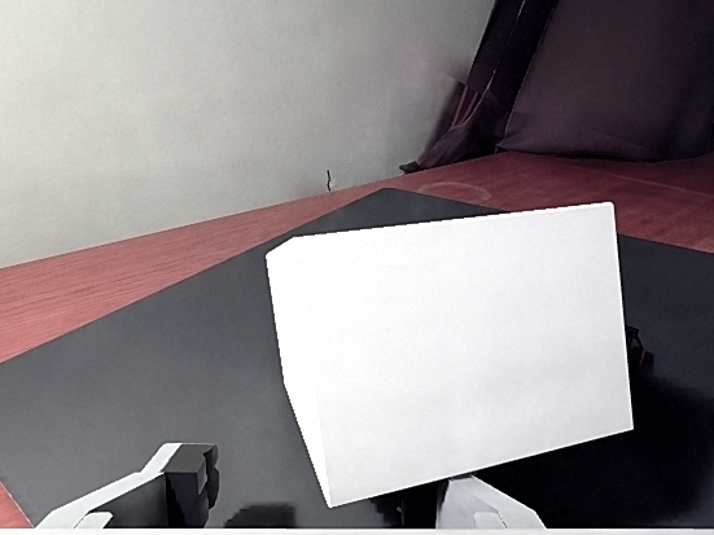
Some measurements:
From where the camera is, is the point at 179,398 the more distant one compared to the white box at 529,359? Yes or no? yes
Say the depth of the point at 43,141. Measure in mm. 314 millimetres
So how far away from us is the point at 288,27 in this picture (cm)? 40 centimetres
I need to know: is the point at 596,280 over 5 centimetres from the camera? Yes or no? yes
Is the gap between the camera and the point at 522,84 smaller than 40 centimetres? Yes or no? no
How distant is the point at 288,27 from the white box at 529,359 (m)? 0.39 metres
